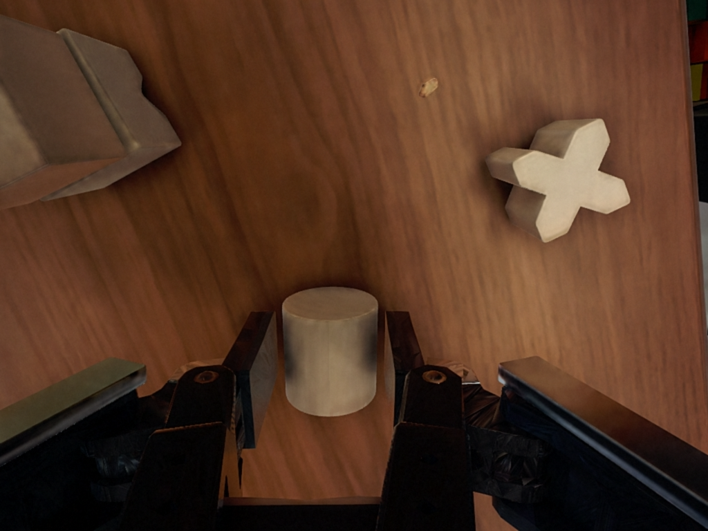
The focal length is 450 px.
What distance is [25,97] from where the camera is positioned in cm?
8.1

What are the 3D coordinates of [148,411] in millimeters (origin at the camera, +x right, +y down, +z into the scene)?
(-42, 30, 92)

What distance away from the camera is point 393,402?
0.109m

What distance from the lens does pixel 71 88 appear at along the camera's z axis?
3.77 inches

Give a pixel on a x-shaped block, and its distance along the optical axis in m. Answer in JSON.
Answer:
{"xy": [552, 205], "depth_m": 0.116}

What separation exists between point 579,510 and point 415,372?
39mm

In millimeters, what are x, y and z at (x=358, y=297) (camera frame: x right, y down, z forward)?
(1, 10, 138)

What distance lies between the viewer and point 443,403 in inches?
3.34

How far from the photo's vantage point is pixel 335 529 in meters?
0.062

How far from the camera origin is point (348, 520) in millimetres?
63

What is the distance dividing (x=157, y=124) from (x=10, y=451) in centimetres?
8.7

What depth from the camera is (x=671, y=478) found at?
0.061 metres

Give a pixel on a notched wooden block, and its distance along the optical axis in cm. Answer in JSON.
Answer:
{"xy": [131, 119], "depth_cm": 11.1}

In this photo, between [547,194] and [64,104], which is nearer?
[64,104]

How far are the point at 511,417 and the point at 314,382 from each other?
59mm

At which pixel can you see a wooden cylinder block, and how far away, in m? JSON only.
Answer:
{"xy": [331, 350], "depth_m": 0.124}

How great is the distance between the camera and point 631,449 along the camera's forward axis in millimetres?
67

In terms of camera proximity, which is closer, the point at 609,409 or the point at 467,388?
the point at 609,409
